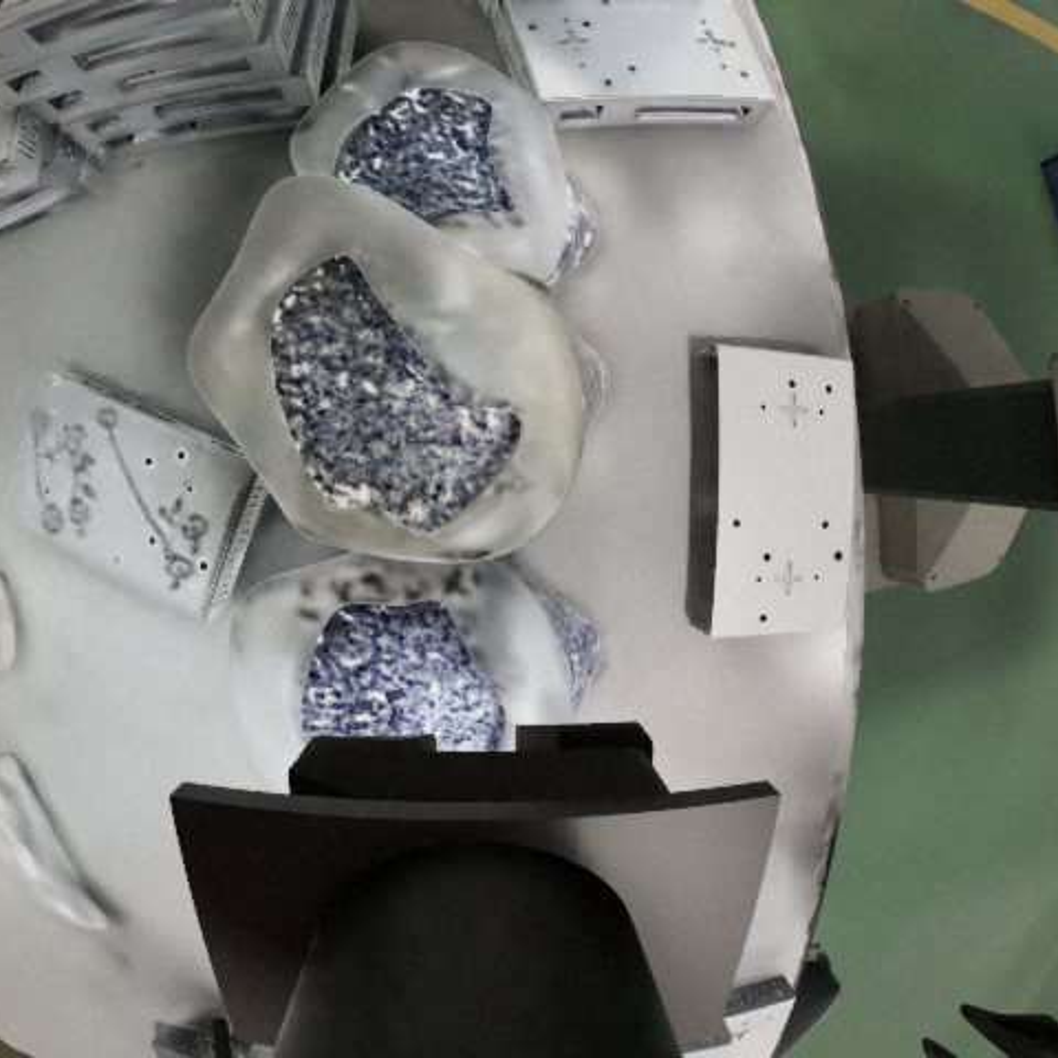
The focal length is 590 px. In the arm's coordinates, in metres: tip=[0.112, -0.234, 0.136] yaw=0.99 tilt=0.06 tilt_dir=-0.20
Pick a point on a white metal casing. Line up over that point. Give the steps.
White metal casing: pixel (812, 472)
Where the gripper would land: (473, 697)
Error right in the image ≈ 0.163 m
Error up in the image ≈ 0.093 m
Image right, in the arm's axes = (cos(yaw), sin(yaw)) = (cos(0.99), sin(0.99)) = (0.549, 0.836)
Image up, in the arm's axes = (-sin(yaw), cos(yaw)) = (-0.836, 0.549)
Move = error right · image right + error up · image up = 0.163 · (0.549, 0.836) + 0.093 · (-0.836, 0.549) = (0.012, 0.187) m
Goal = tip + move = (0.112, -0.234) + (0.012, 0.187) = (0.124, -0.047) m
Distance to move = √(0.012² + 0.187²) = 0.187 m
Lined up to begin with (within 0.02 m)? 0.187 ≥ 0.02, so no
